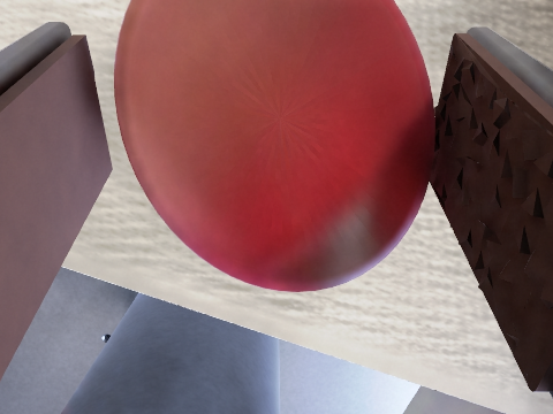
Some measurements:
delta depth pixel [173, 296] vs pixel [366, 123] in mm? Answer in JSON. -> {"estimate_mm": 92}
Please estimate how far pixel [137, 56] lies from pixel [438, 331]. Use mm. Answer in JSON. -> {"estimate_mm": 139}
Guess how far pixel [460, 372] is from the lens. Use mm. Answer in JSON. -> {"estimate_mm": 174}
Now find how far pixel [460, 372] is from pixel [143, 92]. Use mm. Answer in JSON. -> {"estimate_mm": 151}
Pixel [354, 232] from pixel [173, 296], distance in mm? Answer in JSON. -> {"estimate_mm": 103}
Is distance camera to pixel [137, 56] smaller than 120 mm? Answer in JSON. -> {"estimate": true}
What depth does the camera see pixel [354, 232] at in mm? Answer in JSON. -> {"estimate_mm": 76}
